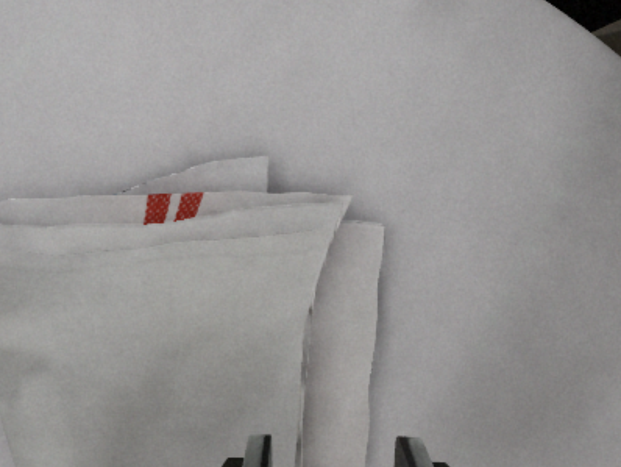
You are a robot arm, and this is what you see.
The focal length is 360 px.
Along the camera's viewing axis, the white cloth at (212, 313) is 15.4 cm out.
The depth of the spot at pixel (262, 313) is 15.5 cm.
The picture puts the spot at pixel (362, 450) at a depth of 18.8 cm.
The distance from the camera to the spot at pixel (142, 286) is 15.1 cm.
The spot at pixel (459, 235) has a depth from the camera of 17.5 cm.
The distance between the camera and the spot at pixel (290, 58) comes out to 15.7 cm.
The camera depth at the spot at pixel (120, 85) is 15.6 cm.
